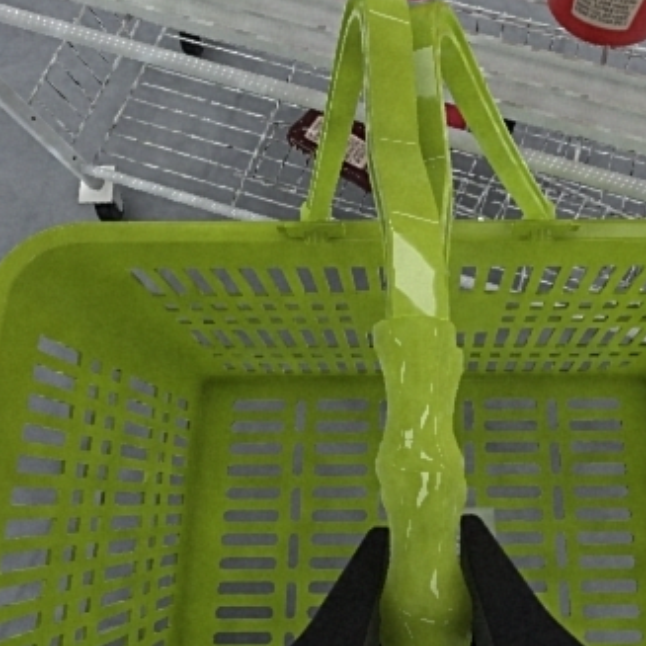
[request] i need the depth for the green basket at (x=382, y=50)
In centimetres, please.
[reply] Somewhere near 11 cm.
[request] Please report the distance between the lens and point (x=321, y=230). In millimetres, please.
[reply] 246 mm from the camera.
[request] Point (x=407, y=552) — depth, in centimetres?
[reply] Close to 9 cm.
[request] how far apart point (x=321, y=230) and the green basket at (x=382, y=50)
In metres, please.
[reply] Roughly 0.13 m in a straight line.
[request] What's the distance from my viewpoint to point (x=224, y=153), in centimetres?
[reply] 84 cm.
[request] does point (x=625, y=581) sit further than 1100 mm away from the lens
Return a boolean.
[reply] False
